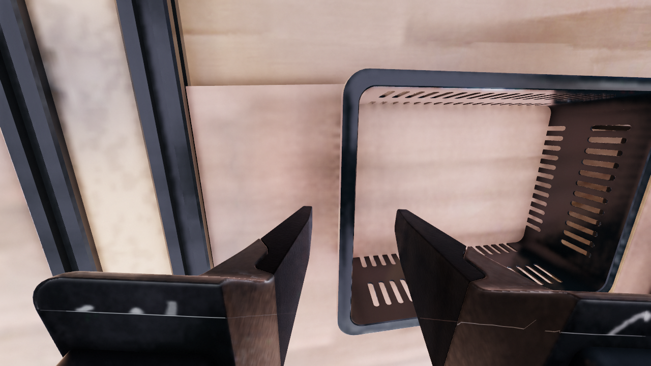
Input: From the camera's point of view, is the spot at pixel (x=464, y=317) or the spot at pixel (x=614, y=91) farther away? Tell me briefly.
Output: The spot at pixel (x=614, y=91).
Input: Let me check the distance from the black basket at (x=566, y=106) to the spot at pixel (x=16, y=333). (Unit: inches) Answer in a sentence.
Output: My estimate is 13.0 inches.
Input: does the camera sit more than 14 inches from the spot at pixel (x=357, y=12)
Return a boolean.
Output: false
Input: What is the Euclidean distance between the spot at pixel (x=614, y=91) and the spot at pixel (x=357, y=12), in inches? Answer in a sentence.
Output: It's about 4.9 inches.
